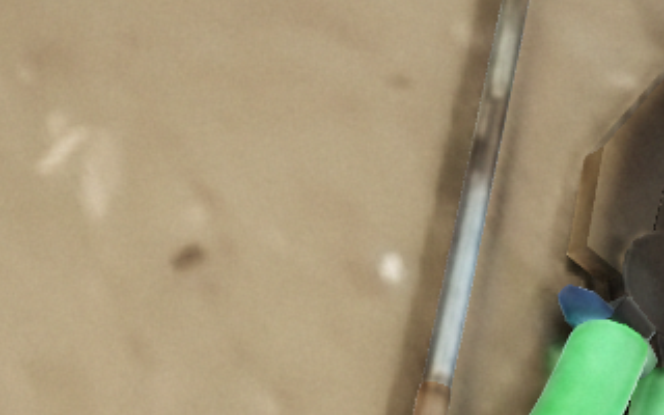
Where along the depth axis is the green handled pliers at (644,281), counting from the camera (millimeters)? 474
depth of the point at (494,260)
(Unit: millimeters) 475
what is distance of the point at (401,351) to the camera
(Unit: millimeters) 456
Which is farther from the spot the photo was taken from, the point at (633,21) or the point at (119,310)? point at (633,21)
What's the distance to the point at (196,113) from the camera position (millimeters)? 451
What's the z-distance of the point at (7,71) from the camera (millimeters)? 433
